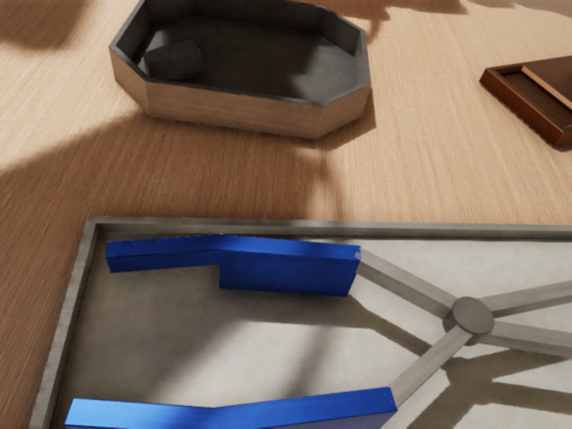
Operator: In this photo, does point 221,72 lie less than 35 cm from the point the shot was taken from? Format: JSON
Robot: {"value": true}
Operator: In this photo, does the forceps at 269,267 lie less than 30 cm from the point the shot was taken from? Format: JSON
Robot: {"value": true}
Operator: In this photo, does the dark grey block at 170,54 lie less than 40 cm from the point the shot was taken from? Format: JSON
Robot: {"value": true}
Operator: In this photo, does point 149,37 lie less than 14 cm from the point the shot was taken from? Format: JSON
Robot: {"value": false}
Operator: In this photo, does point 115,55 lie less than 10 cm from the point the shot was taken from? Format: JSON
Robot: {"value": false}
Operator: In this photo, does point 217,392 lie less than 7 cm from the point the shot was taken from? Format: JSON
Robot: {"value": false}
